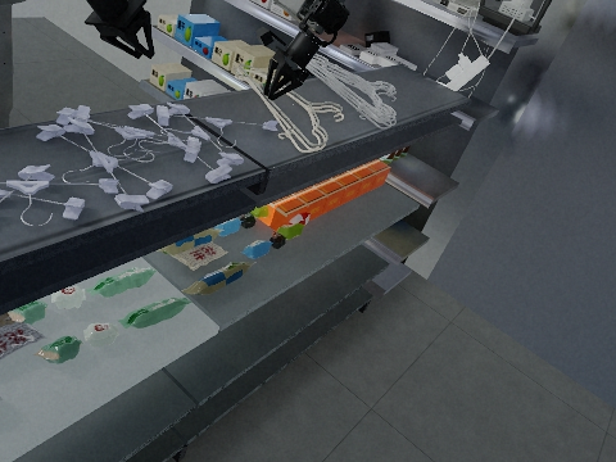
The camera sees the green pack at (x=139, y=320) at a depth of 1.23 meters.
From the green pack at (x=139, y=320) to point (x=267, y=4) it is 1.82 meters.
In this image, the depth of the carton at (x=188, y=25) is roughly 2.85 meters.
As the crow flies, the carton at (x=188, y=25) to point (x=526, y=22) is 1.72 meters.
When point (x=386, y=36) and point (x=308, y=50) are compared by camera distance, the farther is point (x=386, y=36).
In the real scene, point (x=308, y=50) and point (x=289, y=232) are separated by 0.66 meters, point to point.
Comparing point (x=289, y=232) and point (x=526, y=22), the smaller distance from the camera belongs to point (x=289, y=232).
Measured from the camera, the farther of point (x=267, y=4) and point (x=229, y=176) is point (x=267, y=4).
